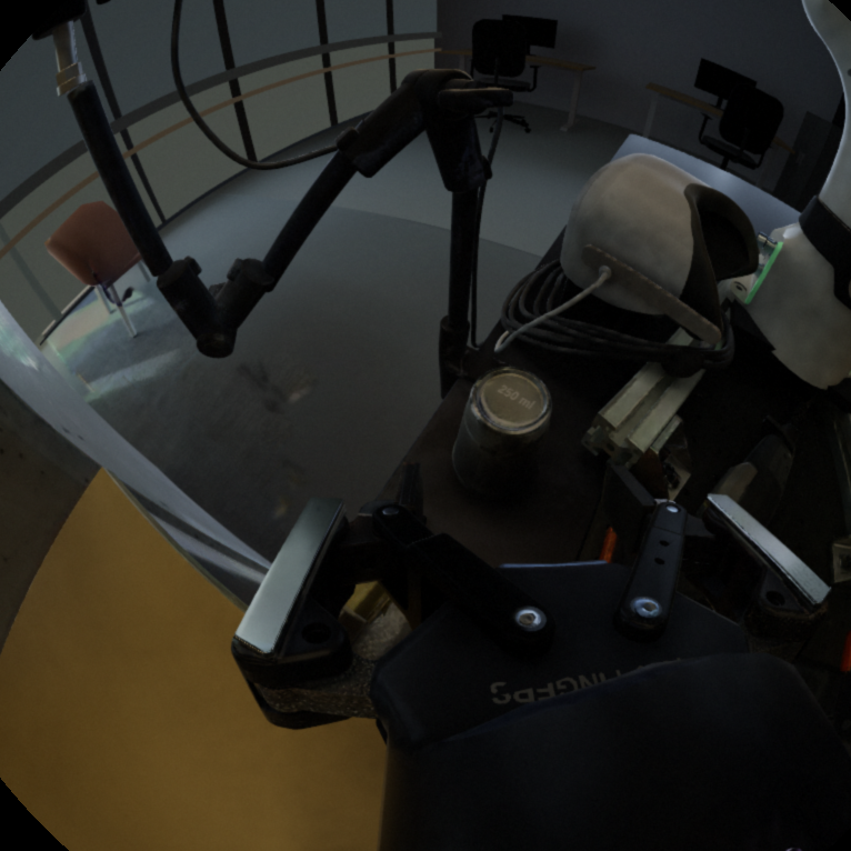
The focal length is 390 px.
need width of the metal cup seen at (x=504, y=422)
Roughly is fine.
5 centimetres.

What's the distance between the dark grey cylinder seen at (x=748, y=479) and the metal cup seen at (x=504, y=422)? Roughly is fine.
18 centimetres.

